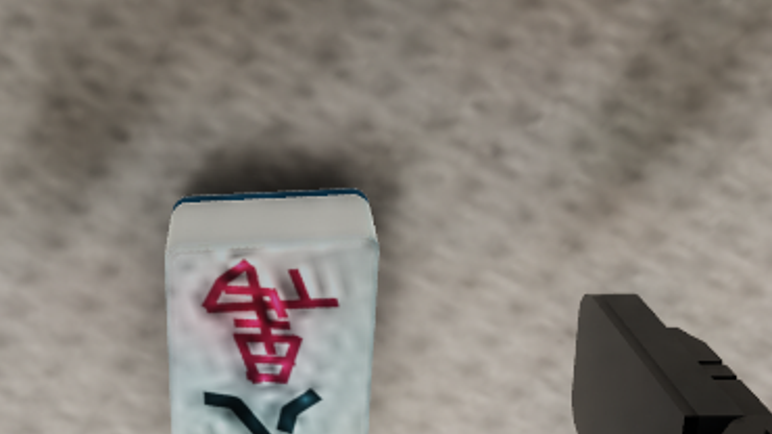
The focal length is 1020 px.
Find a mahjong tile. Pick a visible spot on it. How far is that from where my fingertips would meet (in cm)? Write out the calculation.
Where the fingertips would meet: at (282, 339), depth: about 15.3 cm
Mahjong tile: at (270, 305), depth: about 16.2 cm
Forward = object depth - fingertip depth = 16.2 - 15.3 = 0.9 cm
Right of the fingertips: about -0.2 cm
Down from the fingertips: about -0.4 cm
Straight-line distance = sqrt(forward^2 + right^2 + down^2) = sqrt(0.9^2 + (-0.2)^2 + (-0.4)^2) = 1.0 cm
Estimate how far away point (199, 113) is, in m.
0.171
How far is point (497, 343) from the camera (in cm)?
19.2
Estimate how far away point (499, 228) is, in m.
0.182
